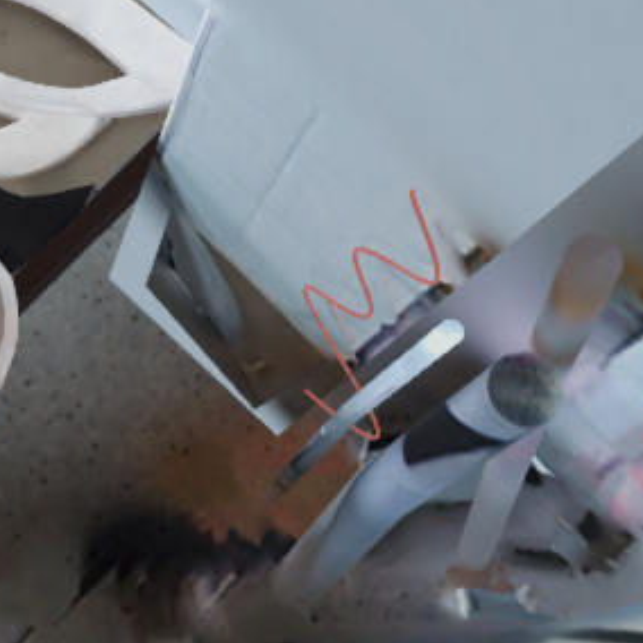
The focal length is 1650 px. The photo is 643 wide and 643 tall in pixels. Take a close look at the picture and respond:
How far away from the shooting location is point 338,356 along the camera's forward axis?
10.134 feet

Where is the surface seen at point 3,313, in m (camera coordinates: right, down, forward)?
(-0.550, -0.013, 2.823)

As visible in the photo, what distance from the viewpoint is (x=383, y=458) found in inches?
116.84

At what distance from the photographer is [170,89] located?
2.978 meters

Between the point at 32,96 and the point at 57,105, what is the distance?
0.154 ft

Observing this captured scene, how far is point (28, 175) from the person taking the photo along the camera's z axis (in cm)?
291.2

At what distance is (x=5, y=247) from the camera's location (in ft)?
9.434

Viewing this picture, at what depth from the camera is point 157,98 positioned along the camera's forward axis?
296.7 centimetres

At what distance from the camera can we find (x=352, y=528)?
318.1 cm

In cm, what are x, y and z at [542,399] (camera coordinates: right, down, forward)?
(33.8, 12.0, 257.7)

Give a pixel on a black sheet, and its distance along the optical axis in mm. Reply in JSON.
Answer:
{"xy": [19, 229], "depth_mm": 2888}

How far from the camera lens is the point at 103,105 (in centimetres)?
293.7
